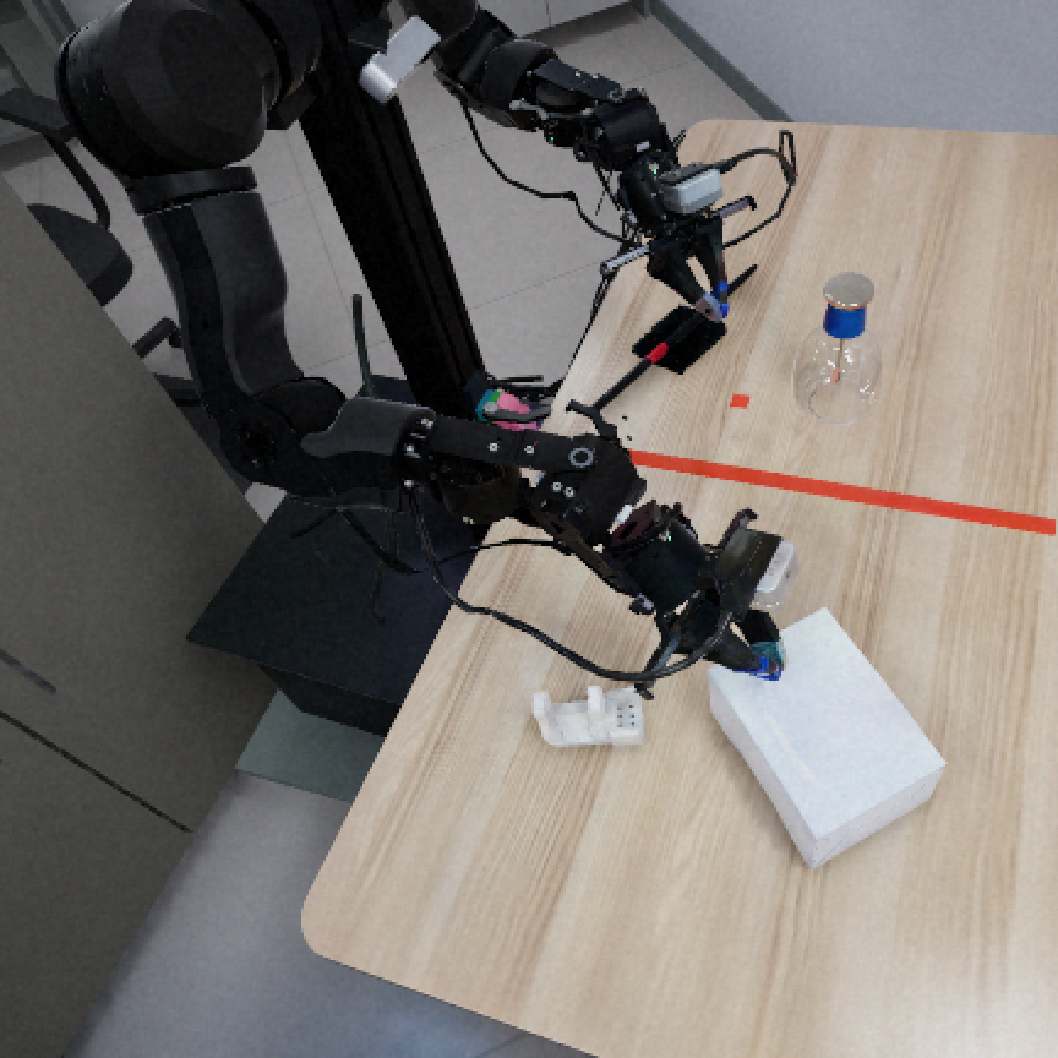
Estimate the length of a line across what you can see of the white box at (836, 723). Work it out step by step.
Physical size ≈ 12.9 cm
Edge pixels: (754, 774), (891, 689)
Apparent size = √((891 − 754)² + (774 − 689)²) = 161 px
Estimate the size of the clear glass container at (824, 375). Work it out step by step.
Physical size ≈ 9.2 cm
Edge pixels: (791, 374), (883, 379)
Apparent size = √((883 − 791)² + (379 − 374)²) = 92 px
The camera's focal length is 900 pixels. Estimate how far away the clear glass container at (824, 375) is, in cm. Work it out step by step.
Depth = focal length × physical size / apparent size = 900 × 9.2 / 92 = 90.0 cm
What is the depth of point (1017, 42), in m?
1.611
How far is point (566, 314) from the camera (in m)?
2.232
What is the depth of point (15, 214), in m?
1.013
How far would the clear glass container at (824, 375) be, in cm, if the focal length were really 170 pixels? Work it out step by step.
Depth = focal length × physical size / apparent size = 170 × 9.2 / 92 = 17.0 cm
